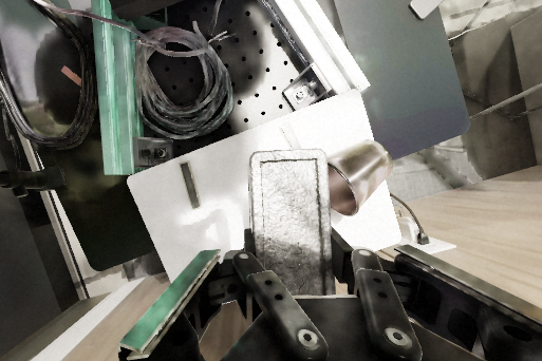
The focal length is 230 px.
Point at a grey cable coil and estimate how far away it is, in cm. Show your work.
Pixel: (194, 40)
Endpoints: (135, 86), (230, 75)
Apparent span = sqrt((230 - 135)^2 + (86 - 75)^2) = 96 px
Real span ≈ 12.2 cm
Depth = focal length * real span / apparent span = 230 * 12.2 / 96 = 29.2 cm
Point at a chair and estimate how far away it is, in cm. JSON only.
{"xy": [514, 116], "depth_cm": 100.1}
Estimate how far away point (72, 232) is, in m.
1.131
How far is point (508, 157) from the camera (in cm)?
103.8
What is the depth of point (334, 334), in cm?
7.6
